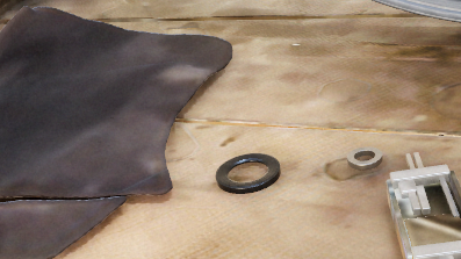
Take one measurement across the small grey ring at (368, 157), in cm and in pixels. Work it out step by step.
True size: about 1.6 cm
Edge pixels: (347, 157), (383, 157)
Size in pixels = 383 - 347 = 36 px
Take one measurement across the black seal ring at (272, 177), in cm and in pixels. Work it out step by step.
True size: about 3.0 cm
Edge pixels: (216, 179), (280, 166)
Size in pixels = sqrt((280 - 216)^2 + (179 - 166)^2) = 65 px
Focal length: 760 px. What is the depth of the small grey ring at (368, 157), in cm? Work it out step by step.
Depth = focal length * true size / size in pixels = 760 * 1.6 / 36 = 33.8 cm
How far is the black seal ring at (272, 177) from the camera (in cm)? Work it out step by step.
Depth = focal length * true size / size in pixels = 760 * 3.0 / 65 = 35.1 cm
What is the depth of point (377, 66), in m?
0.423
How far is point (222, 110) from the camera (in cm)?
41.6
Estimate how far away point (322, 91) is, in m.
0.412
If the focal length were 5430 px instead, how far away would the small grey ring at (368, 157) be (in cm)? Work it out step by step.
Depth = focal length * true size / size in pixels = 5430 * 1.6 / 36 = 241.3 cm
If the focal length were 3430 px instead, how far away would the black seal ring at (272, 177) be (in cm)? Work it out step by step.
Depth = focal length * true size / size in pixels = 3430 * 3.0 / 65 = 158.3 cm
